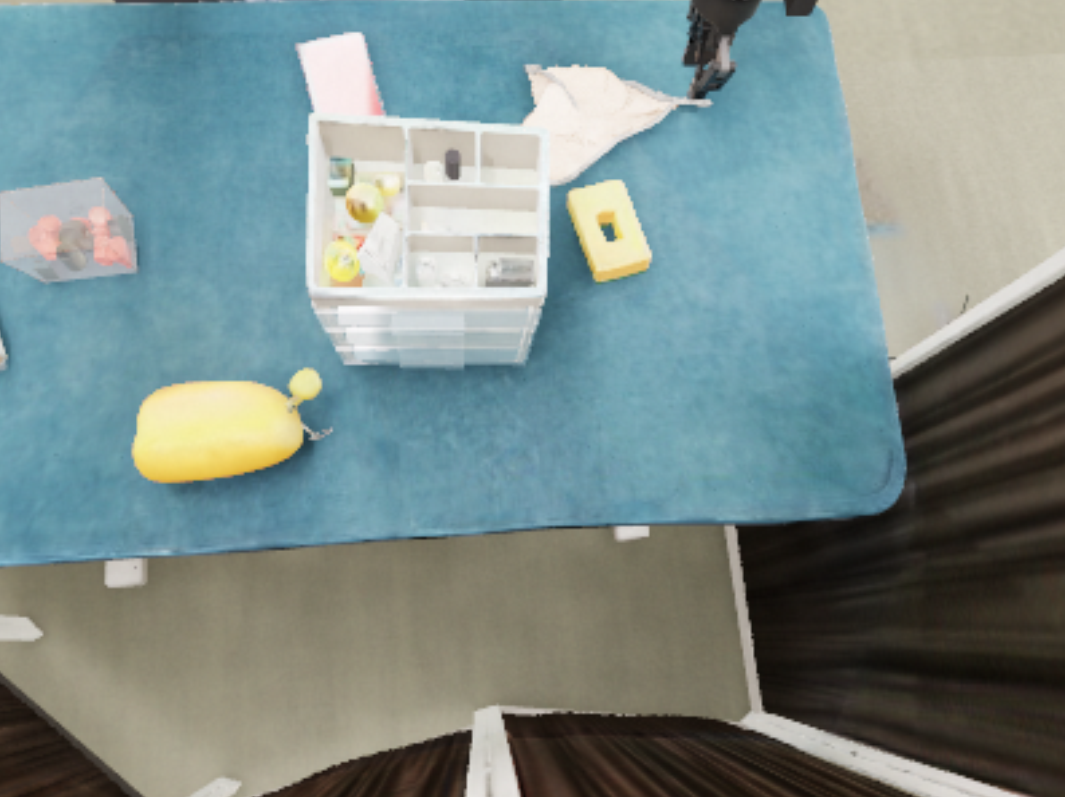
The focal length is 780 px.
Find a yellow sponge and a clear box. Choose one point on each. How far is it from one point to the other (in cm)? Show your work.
Yellow sponge: pixel (604, 202), depth ≈ 92.6 cm
Clear box: pixel (92, 240), depth ≈ 82.9 cm
Difference in the image plane ≈ 55.8 cm
Depth difference = 92.6 - 82.9 = 9.7 cm
Total distance = sqrt(difference in the image plane^2 + depth difference^2) = sqrt(55.8^2 + 9.7^2) = 56.6 cm
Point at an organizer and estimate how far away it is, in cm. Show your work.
Position in the image: (384, 334)
Opposite edges: (424, 367), (429, 121)
Apparent size = sqrt((429 - 424)^2 + (367 - 121)^2) = 246 px
Real size ≈ 25.4 cm
Depth = focal length * real size / apparent size = 780 * 25.4 / 246 = 80.5 cm
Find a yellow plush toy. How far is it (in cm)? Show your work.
Position in the image: (218, 414)
Opposite edges: (222, 381), (233, 474)
Apparent size = sqrt((233 - 222)^2 + (474 - 381)^2) = 94 px
Real size ≈ 9.8 cm
Depth = focal length * real size / apparent size = 780 * 9.8 / 94 = 81.3 cm
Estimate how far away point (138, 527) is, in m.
0.837
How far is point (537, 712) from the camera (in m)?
1.475
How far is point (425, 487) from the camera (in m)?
0.865
